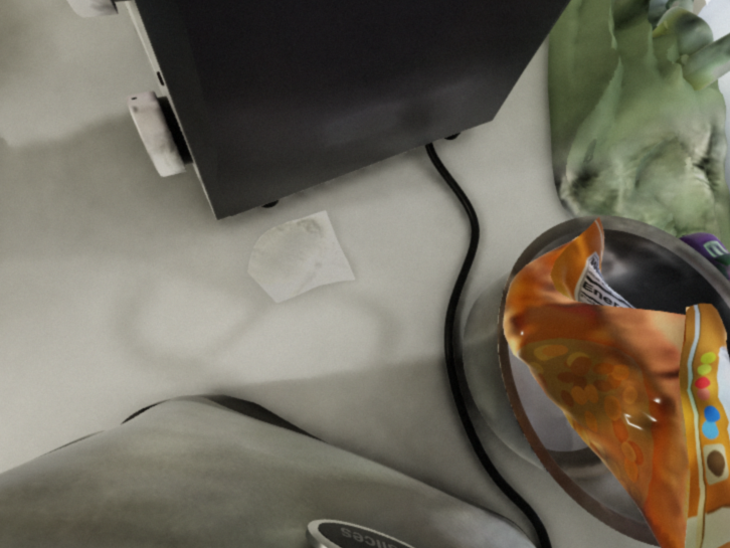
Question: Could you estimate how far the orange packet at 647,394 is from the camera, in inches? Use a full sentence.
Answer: The orange packet at 647,394 has a depth from the camera of 4.5 inches.

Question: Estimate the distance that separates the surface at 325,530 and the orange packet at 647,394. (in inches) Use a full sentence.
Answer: The real-world distance between the surface at 325,530 and the orange packet at 647,394 is approximately 4.5 inches.

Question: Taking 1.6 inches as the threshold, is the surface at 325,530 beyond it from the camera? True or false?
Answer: true

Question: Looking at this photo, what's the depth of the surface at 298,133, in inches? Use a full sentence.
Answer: Along the camera's viewing axis, the surface at 298,133 is 7.1 inches out.

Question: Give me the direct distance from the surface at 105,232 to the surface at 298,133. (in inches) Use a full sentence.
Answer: A straight line from the surface at 105,232 to the surface at 298,133 would be 6.3 inches long.

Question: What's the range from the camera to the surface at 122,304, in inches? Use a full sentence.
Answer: In camera coordinates, the surface at 122,304 has a depth of 8.8 inches.

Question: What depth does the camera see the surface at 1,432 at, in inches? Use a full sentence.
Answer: The surface at 1,432 lies at roughly 7.7 inches from the camera.

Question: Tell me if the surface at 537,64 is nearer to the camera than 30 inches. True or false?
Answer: true

